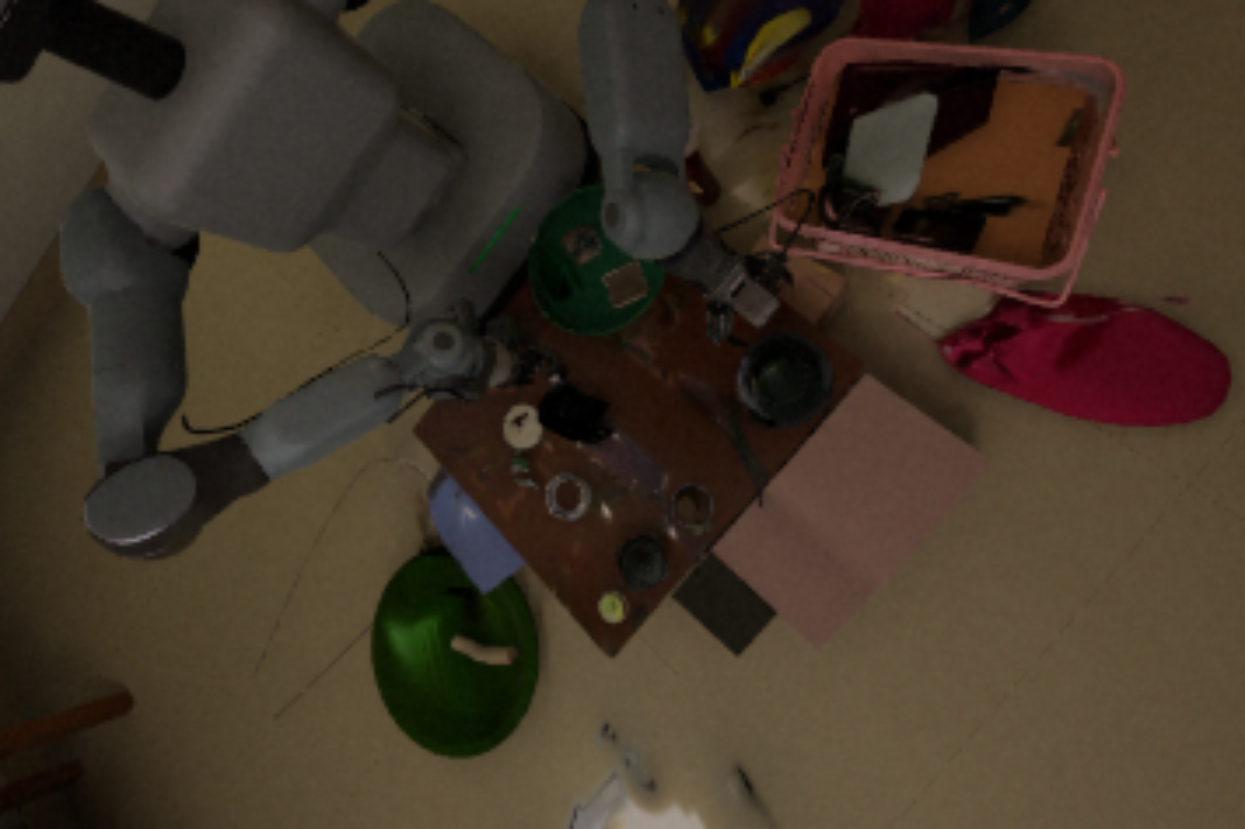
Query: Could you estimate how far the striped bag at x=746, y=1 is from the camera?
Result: Around 121.4 cm.
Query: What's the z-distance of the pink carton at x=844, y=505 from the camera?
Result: It's 100.3 cm away.
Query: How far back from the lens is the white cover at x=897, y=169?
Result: Its depth is about 96.6 cm.
